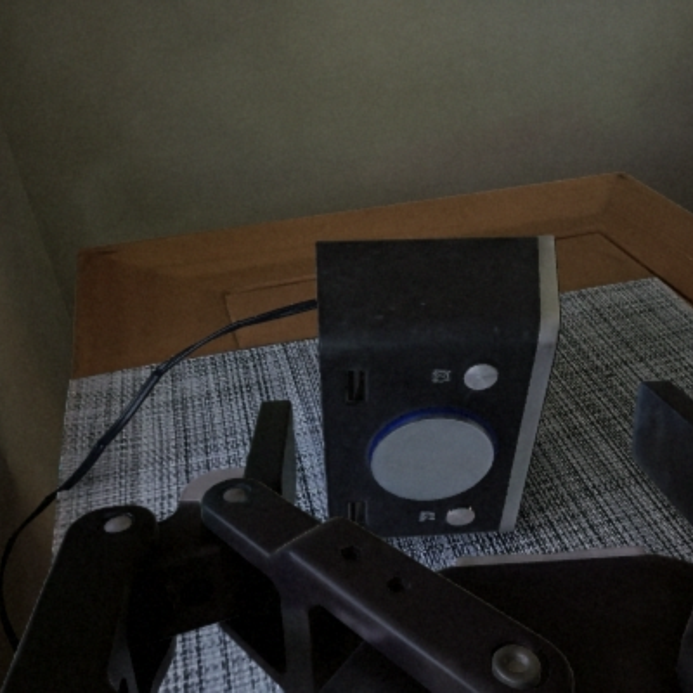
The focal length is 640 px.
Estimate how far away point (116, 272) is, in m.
0.391
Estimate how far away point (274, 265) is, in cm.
39.9
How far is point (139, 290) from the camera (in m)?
0.376
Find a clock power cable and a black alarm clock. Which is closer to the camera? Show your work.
Clock power cable: pixel (182, 354), depth ~ 24.5 cm
Black alarm clock: pixel (402, 427), depth ~ 19.4 cm
Depths: 19.4 < 24.5
Closer: black alarm clock
